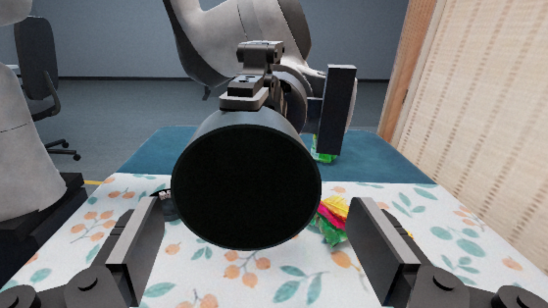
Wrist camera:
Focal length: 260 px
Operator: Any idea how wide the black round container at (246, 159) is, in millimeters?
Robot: About 79 mm, judging by the image.
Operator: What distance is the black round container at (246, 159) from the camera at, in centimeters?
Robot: I'd say 19.6 cm.
